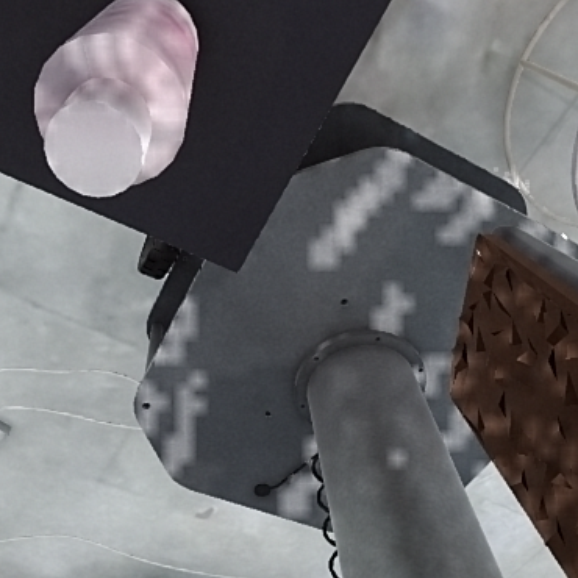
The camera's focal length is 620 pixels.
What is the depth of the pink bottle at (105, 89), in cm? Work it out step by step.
True size ~ 3.8 cm
Opposite edges: (39, 79), (188, 103)
Size in pixels = sqrt((188 - 39)**2 + (103 - 79)**2) = 151 px
Depth = focal length * true size / size in pixels = 620 * 3.8 / 151 = 15.6 cm
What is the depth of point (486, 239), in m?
0.080
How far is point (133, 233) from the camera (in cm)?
116.1
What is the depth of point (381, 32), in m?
0.989
